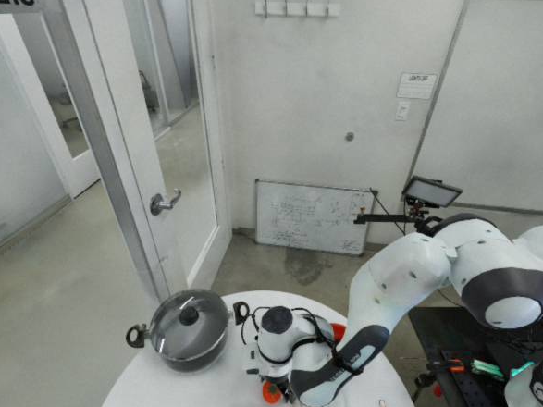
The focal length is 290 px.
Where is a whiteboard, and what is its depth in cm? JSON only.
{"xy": [290, 216], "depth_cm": 226.1}
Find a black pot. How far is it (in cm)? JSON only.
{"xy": [194, 364], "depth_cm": 85.1}
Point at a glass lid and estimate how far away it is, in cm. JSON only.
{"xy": [199, 310], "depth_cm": 93.3}
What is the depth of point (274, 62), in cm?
168.3
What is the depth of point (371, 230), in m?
2.269
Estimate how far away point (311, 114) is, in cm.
182.2
